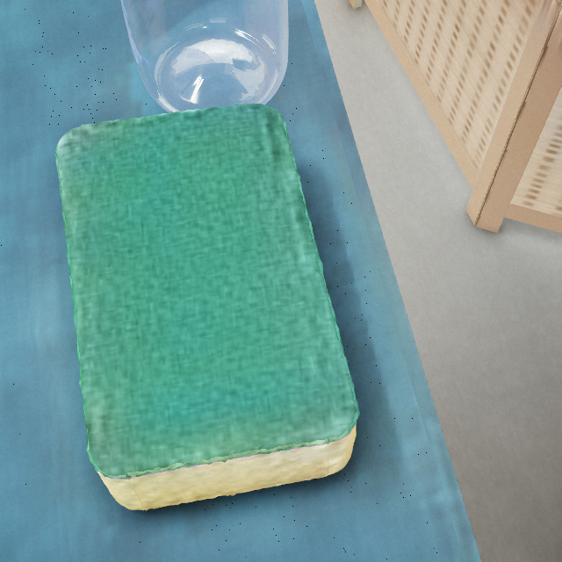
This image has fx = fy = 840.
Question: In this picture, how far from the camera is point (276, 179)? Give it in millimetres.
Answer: 237 mm

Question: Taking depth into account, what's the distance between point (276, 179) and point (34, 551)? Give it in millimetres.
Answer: 118 mm

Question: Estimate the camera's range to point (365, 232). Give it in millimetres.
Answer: 262 mm

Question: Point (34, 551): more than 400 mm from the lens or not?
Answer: no

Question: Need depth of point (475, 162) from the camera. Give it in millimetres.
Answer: 1151 mm

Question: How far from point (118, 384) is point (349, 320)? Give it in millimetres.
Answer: 73 mm

